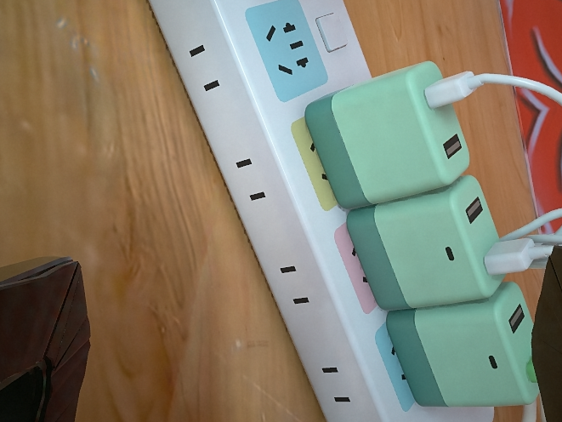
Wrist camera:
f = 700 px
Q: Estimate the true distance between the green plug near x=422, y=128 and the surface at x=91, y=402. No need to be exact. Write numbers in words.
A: five inches
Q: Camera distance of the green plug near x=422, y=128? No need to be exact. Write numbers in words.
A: nine inches
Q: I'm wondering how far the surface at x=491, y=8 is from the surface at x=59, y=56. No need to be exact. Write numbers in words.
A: fourteen inches
